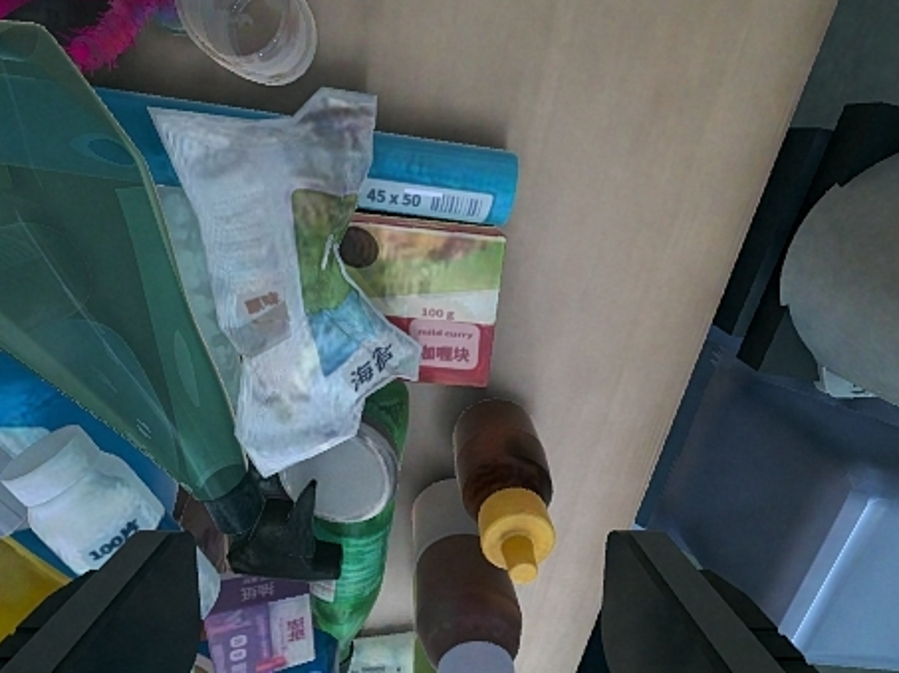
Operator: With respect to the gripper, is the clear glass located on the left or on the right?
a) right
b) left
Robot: b
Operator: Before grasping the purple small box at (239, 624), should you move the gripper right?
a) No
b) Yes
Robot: a
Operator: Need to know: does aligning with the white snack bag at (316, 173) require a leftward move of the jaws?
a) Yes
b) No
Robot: a
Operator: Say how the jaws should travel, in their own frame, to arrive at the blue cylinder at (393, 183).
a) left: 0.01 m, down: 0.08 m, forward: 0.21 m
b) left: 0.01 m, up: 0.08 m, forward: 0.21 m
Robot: b
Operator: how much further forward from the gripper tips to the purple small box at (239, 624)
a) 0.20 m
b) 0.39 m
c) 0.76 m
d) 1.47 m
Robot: a
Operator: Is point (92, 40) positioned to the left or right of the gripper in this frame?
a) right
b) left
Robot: b
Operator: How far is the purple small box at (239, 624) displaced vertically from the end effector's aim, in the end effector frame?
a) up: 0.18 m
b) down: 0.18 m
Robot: b
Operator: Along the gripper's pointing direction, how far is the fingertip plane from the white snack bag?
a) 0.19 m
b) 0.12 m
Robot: a
